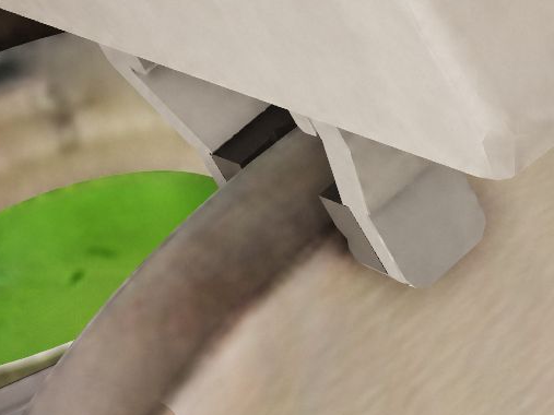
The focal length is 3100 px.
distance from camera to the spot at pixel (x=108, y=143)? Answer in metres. That's 1.164 metres.
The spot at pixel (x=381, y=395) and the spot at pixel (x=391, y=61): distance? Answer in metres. Estimated: 0.115 metres.
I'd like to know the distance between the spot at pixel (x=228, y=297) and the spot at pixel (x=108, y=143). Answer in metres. I get 0.677 metres.
